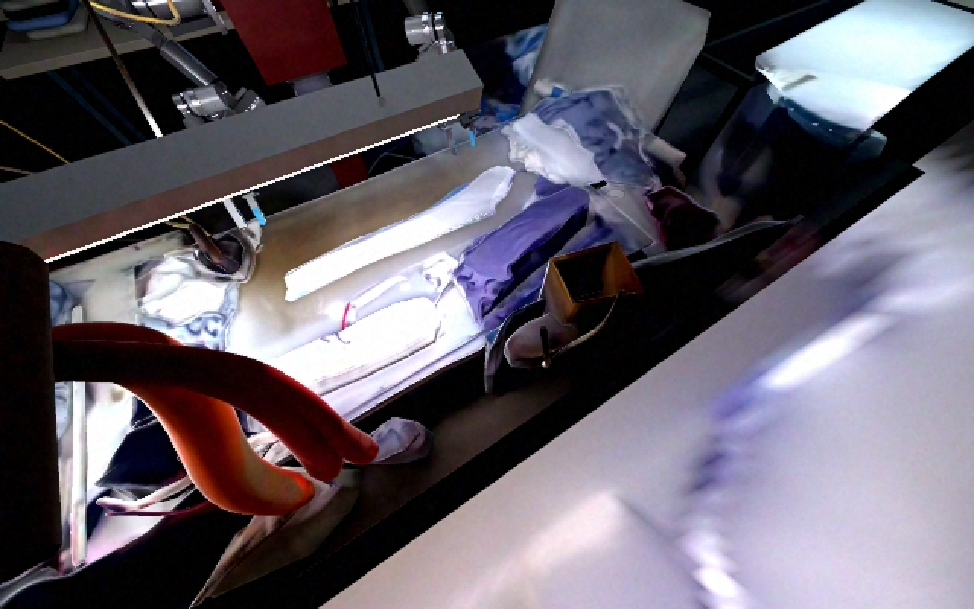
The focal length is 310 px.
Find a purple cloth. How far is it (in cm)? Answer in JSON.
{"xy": [496, 270], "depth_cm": 86.9}
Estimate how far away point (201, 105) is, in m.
0.781
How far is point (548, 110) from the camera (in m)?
1.203
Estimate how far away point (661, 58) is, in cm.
116.9
